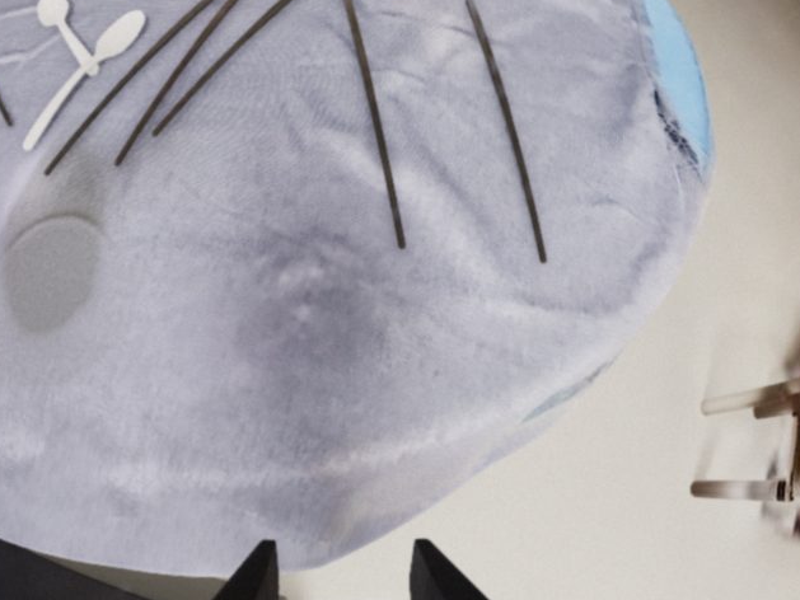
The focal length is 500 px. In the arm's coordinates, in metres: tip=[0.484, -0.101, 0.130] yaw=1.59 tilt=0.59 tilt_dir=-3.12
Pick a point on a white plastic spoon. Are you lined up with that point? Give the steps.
White plastic spoon: at (118, 43)
Going straight down, the gripper lands at: (337, 500)
Offset right in the image ≈ -0.175 m
Offset up in the image ≈ 0.343 m
Image right, in the arm's axes = (cos(yaw), sin(yaw)) = (cos(1.59), sin(1.59)) = (-0.019, 1.000)
Image up, in the arm's axes = (-sin(yaw), cos(yaw)) = (-1.000, -0.019)
Move = offset right × image right + offset up × image up = -0.175 × (-0.019, 1.000) + 0.343 × (-1.000, -0.019) = (-0.340, -0.182) m
Goal = tip + move = (0.484, -0.101) + (-0.340, -0.182) = (0.144, -0.283) m
Distance to move = √((-0.340)² + (-0.182)²) = 0.386 m
Lined up (within 0.02 m)? 0.386 ≥ 0.02, so no
